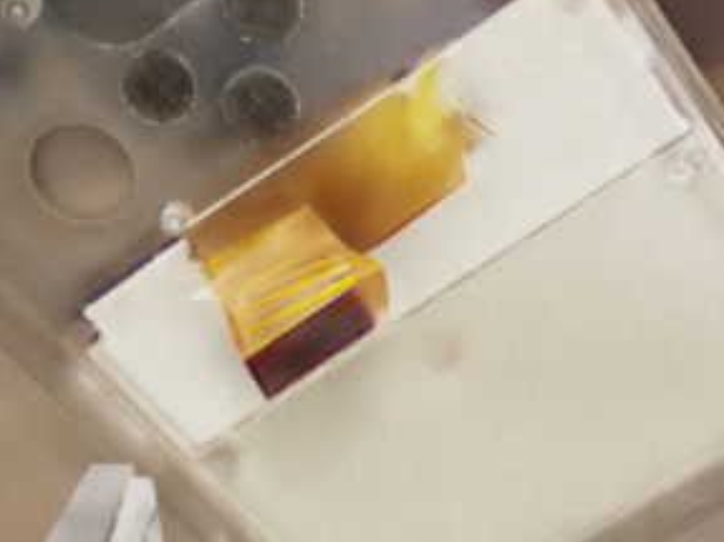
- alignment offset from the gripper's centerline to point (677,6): 13 mm to the right, then 45 mm up
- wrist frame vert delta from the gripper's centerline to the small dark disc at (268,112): 35 mm up
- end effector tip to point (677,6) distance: 61 mm
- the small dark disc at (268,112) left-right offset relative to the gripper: 33 mm to the left
